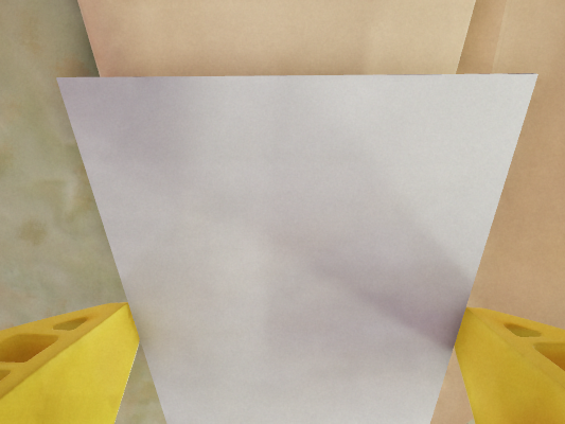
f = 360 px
How far are the folded paper @ 301,313 and the surface at 223,409 from each other in meters? A rough figure will do. Tell me briefly.
Approximately 0.05 meters.
How far are the surface at 16,365 and the surface at 409,287 from each other in meters? A rough figure will do. Tell me briefly.
Approximately 0.08 meters.
How far are the surface at 154,141 and the surface at 335,339 from each other in meters? A rough figure will do. Tell me briefly.
Approximately 0.07 meters.
How far are the surface at 33,173 and the surface at 236,259 from each other in meters? A rough figure will do. Tell me briefly.
Approximately 0.09 meters.
